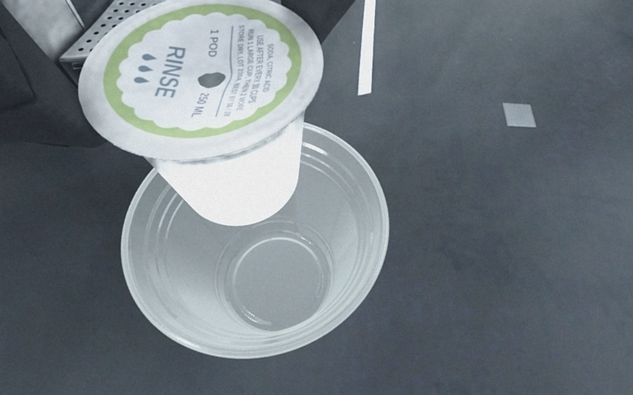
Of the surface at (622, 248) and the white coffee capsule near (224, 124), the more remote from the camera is the surface at (622, 248).
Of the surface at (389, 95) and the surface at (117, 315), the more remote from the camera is the surface at (389, 95).
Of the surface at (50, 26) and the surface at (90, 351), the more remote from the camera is the surface at (50, 26).
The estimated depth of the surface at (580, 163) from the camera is 9 inches.
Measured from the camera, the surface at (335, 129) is 10 inches away.
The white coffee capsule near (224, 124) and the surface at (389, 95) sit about 9 inches from each other.
